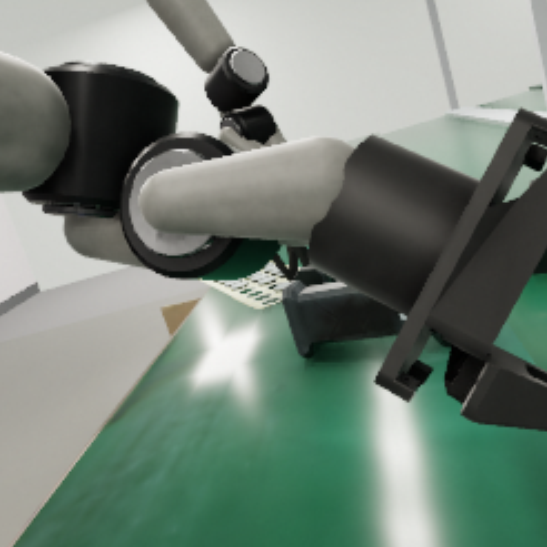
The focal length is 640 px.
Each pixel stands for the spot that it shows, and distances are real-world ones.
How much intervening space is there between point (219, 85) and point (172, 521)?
0.532 m

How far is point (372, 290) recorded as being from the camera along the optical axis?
232 millimetres

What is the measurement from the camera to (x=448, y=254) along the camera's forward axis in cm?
20.5

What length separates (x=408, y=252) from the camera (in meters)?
0.215

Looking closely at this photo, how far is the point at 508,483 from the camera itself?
31.6 centimetres

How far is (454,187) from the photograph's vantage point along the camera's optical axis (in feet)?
0.713

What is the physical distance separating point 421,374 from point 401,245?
0.209 feet

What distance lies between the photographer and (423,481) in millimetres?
339

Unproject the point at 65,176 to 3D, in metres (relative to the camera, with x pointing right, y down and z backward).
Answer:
(-0.083, -0.039, -0.257)

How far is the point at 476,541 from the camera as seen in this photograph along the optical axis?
0.284m

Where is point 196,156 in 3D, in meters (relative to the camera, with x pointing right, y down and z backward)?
(-0.029, -0.044, -0.240)

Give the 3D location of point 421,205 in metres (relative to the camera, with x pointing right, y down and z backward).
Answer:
(0.050, -0.023, -0.214)

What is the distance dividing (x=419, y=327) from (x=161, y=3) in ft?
2.184

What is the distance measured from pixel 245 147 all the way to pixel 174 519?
1.599 feet

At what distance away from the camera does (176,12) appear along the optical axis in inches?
29.54

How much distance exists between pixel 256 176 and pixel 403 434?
0.228 m

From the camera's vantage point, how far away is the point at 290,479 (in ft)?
1.247
